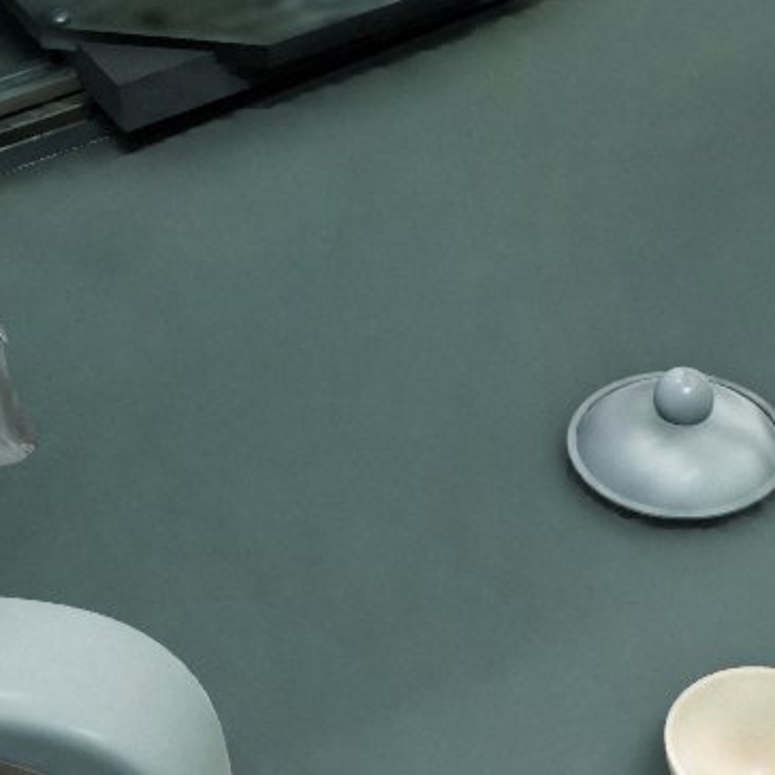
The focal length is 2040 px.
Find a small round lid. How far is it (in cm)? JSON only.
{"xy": [662, 466], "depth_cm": 52.9}
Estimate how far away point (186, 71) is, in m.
0.69
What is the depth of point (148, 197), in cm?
68.8
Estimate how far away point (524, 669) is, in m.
0.49
